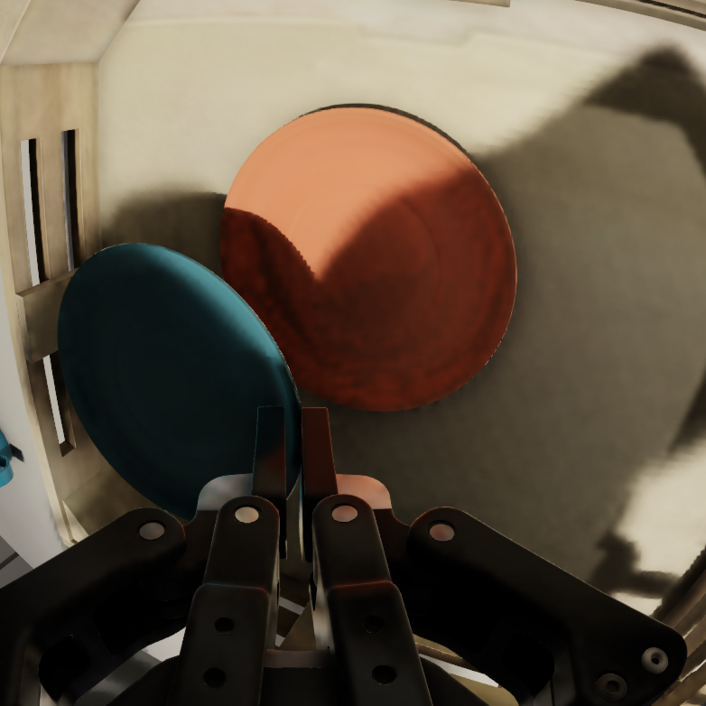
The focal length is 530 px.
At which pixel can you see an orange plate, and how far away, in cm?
(418, 262), 15.8 cm

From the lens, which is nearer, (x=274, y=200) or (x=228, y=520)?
(x=228, y=520)

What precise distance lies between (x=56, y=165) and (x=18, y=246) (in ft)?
0.12

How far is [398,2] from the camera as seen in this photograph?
0.13 metres

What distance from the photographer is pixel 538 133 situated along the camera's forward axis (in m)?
0.13

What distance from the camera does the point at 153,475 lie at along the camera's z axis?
0.18 m

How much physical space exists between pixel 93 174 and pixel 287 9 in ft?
0.36

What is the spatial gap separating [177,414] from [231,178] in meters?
0.08

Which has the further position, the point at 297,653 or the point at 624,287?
the point at 624,287

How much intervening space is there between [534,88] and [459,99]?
22 mm

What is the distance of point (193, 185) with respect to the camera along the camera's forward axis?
18.0cm

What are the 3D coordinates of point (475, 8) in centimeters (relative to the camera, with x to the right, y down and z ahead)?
(3.7, -9.3, 12.2)

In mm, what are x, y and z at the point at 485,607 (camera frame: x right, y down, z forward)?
(28, 52, 98)

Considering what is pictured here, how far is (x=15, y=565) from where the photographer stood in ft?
2.53

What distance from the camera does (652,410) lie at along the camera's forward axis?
0.15 metres

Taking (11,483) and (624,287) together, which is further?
(11,483)

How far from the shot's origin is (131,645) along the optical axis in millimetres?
89

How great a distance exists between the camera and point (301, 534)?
4.81 inches
